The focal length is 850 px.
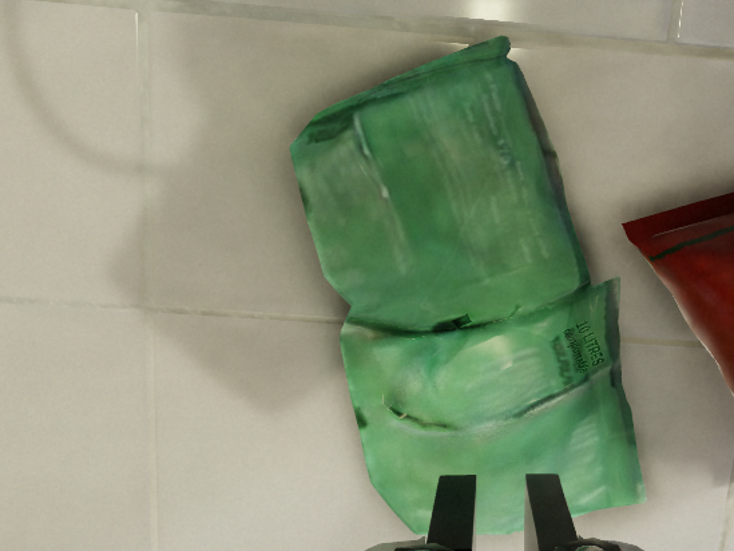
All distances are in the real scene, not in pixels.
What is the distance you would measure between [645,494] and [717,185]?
11.9 cm

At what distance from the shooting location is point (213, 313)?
0.316 meters

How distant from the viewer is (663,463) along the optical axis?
1.046 feet

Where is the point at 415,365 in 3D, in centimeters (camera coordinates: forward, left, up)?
(30.1, -1.8, -3.1)

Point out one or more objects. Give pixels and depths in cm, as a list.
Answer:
- green packet (469, 328): 29.6 cm

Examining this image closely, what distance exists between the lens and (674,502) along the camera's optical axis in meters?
0.324

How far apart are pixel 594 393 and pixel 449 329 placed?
0.193 ft

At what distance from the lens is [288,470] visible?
1.097 feet

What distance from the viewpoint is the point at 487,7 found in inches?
10.61

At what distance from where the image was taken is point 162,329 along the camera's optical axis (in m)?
0.320

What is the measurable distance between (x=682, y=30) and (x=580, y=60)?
0.035 meters

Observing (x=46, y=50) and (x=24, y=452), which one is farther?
(x=24, y=452)

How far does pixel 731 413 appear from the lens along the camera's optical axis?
0.309m

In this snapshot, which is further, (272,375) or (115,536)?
(115,536)

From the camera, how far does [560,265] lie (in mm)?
286

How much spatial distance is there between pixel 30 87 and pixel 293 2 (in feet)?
0.300

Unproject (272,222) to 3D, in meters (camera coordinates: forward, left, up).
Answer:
(0.302, 0.032, 0.019)
